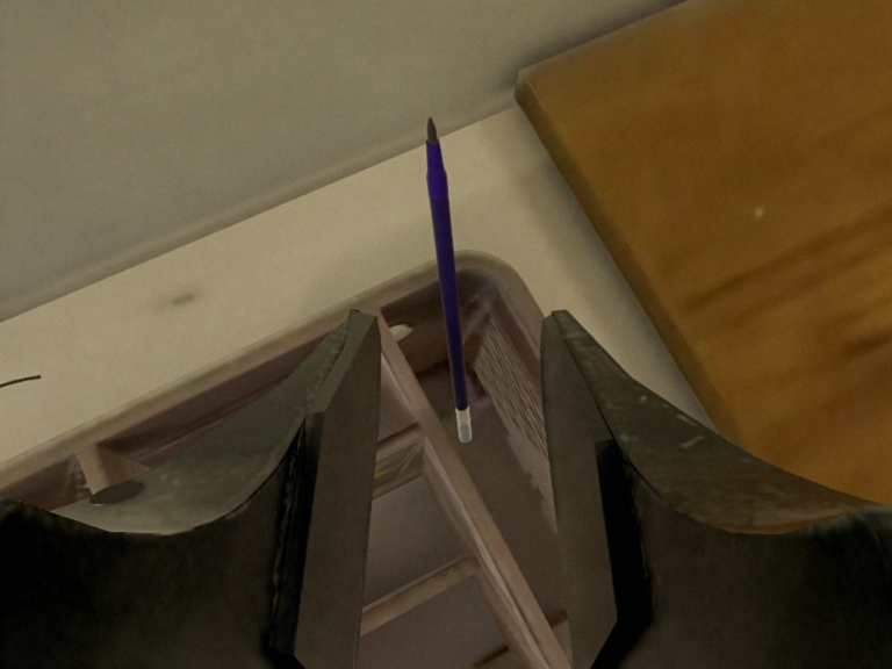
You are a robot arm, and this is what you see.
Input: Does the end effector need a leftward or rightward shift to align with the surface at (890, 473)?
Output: From what I can see, right.
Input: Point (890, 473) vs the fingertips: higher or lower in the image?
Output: Point (890, 473) is lower in the image.
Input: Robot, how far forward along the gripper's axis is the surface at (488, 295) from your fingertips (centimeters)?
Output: The surface at (488, 295): 3.1 cm.
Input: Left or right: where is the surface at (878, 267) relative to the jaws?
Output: For the surface at (878, 267), it's right.
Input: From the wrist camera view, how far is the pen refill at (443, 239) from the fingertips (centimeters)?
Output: 2.8 cm in a straight line.
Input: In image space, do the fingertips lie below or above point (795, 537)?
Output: In the picture, the fingertips are above point (795, 537).
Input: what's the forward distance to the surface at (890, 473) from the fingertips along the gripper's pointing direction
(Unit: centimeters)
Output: About 1.1 cm, forward only.
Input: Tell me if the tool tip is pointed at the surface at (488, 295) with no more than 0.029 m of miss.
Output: No
